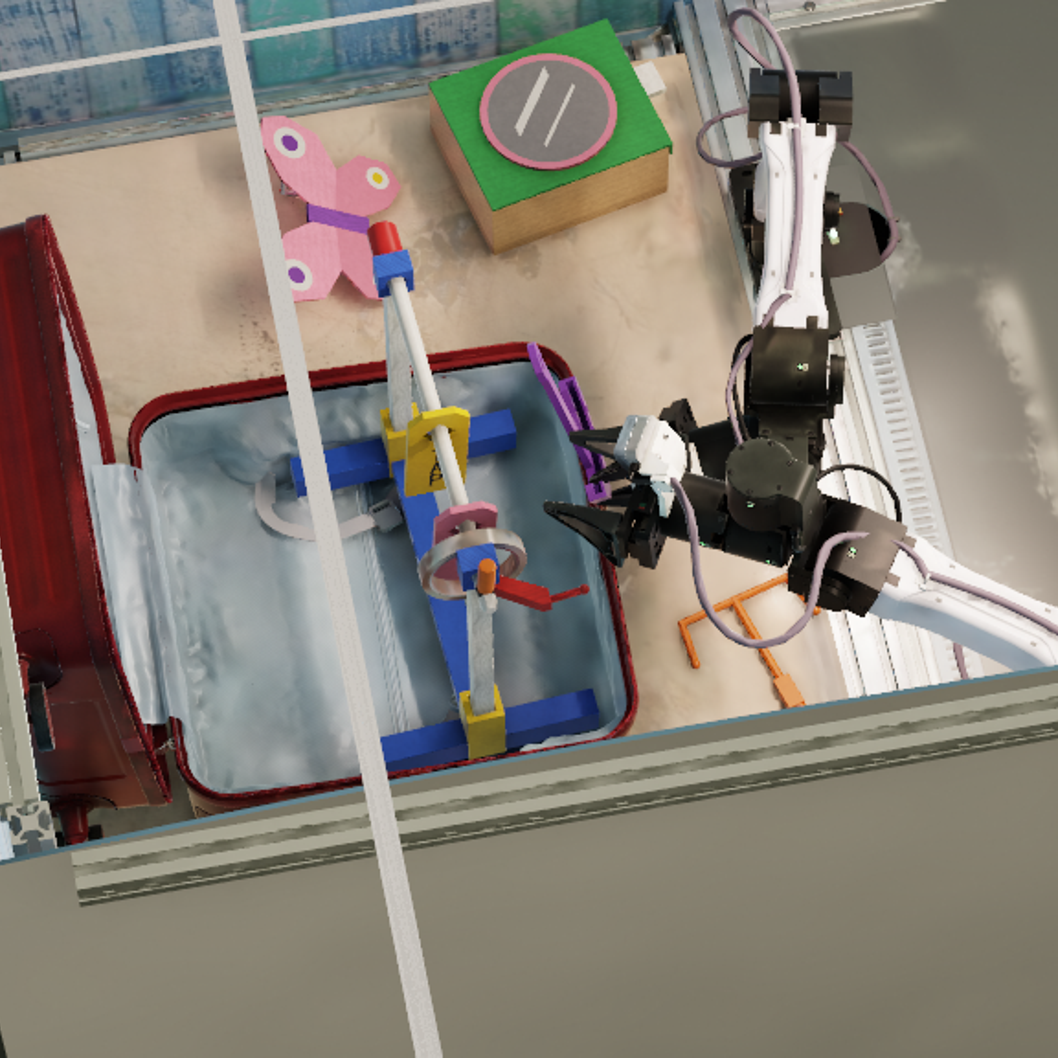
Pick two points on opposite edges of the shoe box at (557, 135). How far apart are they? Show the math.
Actual span ≈ 17.7 cm
Opposite edges: (525, 47), (589, 220)
Span in pixels = √((589 − 525)² + (220 − 47)²) = 184 px
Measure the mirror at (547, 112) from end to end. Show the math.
Actual span ≈ 13.0 cm
Opposite edges: (479, 112), (616, 112)
Span in pixels = 616 − 479 = 137 px
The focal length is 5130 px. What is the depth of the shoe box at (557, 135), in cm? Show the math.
Depth = focal length × actual span / span in pixels = 5130 × 17.7 / 184 = 493.5 cm
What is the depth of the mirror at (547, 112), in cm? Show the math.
Depth = focal length × actual span / span in pixels = 5130 × 13.0 / 137 = 486.8 cm
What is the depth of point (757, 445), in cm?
418.2
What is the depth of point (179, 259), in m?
4.911
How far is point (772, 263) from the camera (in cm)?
443.5
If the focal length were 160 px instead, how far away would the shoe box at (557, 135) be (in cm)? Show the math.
Depth = focal length × actual span / span in pixels = 160 × 17.7 / 184 = 15.4 cm
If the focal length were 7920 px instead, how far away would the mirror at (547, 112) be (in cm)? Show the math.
Depth = focal length × actual span / span in pixels = 7920 × 13.0 / 137 = 751.5 cm
